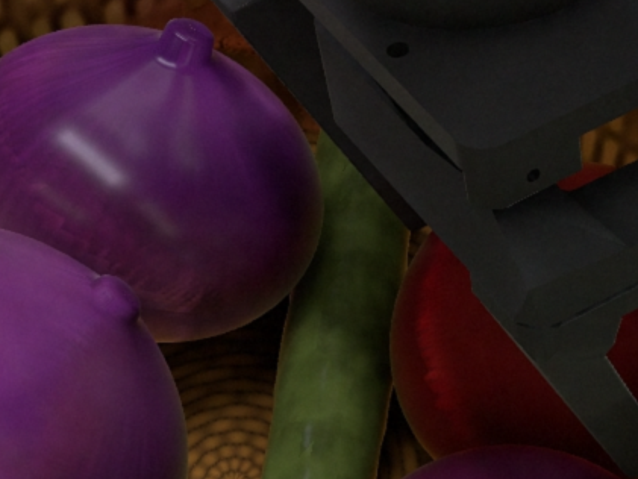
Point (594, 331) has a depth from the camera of 0.35 m.
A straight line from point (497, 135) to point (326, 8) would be 0.05 m long.
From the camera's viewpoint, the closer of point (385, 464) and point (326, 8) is point (326, 8).
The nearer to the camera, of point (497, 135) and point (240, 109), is point (497, 135).
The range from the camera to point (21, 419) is 0.38 m.
